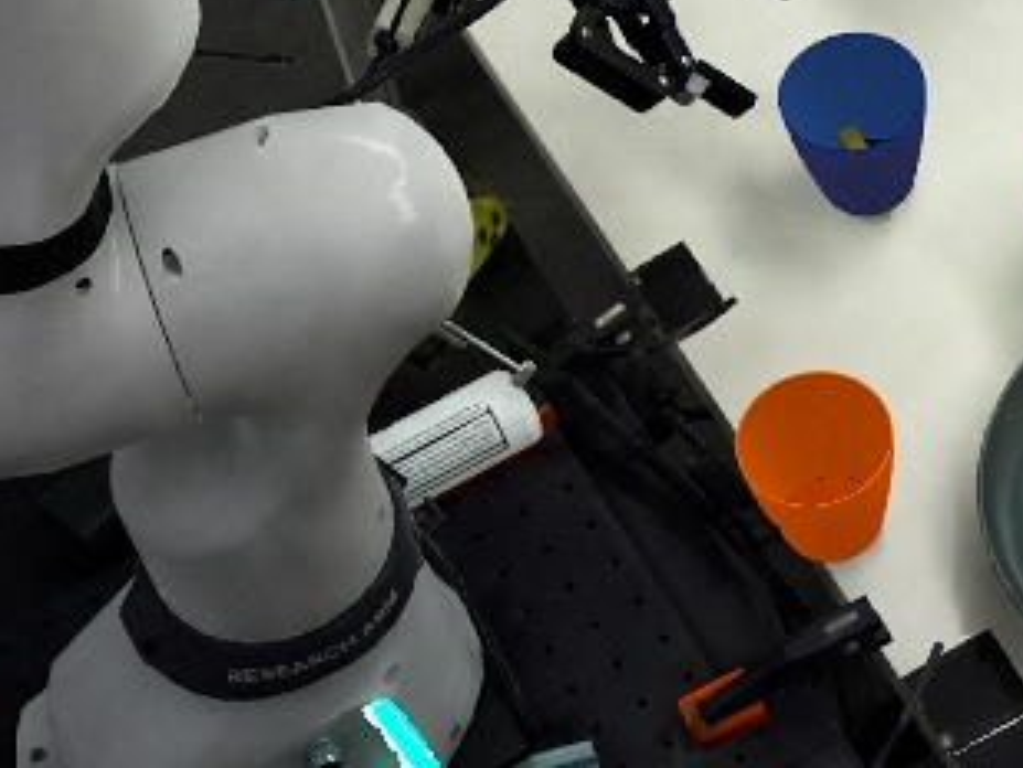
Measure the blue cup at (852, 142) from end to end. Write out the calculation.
Physical size ≈ 9.7 cm
Endpoints: (852, 33), (852, 215)
Apparent size = 215 - 33 = 182 px
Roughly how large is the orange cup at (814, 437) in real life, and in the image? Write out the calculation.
Physical size ≈ 9.4 cm
Endpoints: (814, 370), (814, 559)
Apparent size = 559 - 370 = 189 px
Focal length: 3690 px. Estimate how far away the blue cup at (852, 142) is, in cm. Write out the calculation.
Depth = focal length * physical size / apparent size = 3690 * 9.7 / 182 = 196.7 cm
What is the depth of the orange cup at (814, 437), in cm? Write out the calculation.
Depth = focal length * physical size / apparent size = 3690 * 9.4 / 189 = 183.5 cm
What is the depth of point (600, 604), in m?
1.805
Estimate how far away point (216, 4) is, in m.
3.134
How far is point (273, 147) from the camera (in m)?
1.463
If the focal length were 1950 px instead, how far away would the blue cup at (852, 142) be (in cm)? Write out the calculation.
Depth = focal length * physical size / apparent size = 1950 * 9.7 / 182 = 103.9 cm
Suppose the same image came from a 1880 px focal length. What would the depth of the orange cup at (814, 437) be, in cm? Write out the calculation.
Depth = focal length * physical size / apparent size = 1880 * 9.4 / 189 = 93.5 cm
